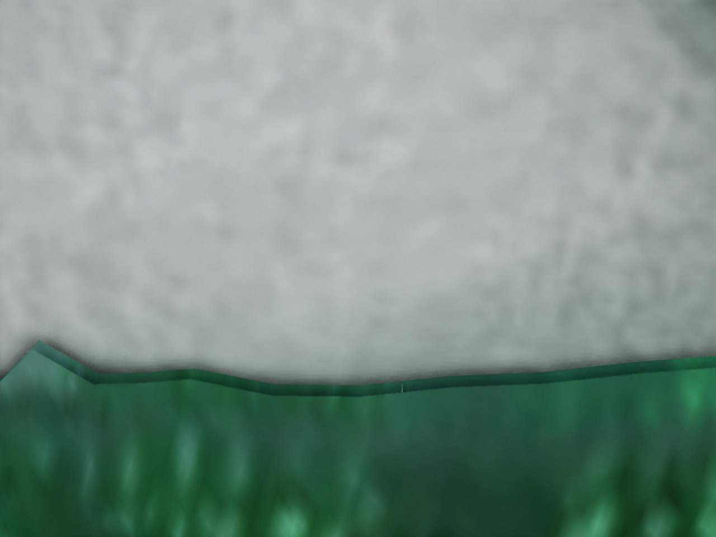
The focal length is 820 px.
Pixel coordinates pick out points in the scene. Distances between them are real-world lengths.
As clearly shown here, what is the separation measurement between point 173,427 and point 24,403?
0.015 m

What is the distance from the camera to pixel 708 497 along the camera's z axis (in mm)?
64

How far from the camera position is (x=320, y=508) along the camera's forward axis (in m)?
0.068

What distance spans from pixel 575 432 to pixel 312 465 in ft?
0.071

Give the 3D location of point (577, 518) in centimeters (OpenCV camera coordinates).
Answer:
(1.8, 2.0, 6.6)

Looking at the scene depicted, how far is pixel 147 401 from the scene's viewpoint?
7.2 cm

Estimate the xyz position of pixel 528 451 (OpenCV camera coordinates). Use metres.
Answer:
(0.014, 0.015, 0.067)

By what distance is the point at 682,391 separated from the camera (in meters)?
0.065

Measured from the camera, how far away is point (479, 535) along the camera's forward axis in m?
0.067

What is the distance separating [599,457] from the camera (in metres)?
0.066

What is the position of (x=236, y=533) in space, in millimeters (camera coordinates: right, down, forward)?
(-10, 22, 69)

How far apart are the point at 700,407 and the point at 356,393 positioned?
0.091 feet

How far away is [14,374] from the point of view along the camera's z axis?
75 mm

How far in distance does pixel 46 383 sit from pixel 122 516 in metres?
0.014

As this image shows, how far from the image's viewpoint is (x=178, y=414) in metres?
0.071

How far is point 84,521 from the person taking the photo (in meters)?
0.073

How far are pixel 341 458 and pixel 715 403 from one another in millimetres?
30
